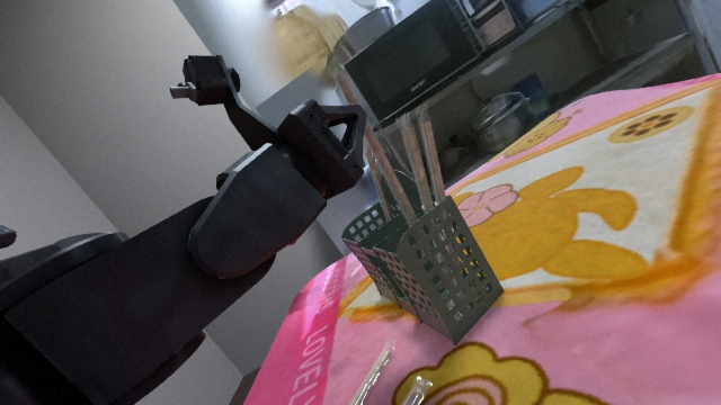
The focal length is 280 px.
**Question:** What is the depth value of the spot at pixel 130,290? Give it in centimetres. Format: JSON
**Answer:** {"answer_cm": 13.0}

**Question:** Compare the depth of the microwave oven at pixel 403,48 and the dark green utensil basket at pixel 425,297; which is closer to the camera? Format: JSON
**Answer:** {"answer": "dark green utensil basket"}

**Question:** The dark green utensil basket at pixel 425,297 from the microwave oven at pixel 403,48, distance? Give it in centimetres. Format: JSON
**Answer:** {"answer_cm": 103.8}

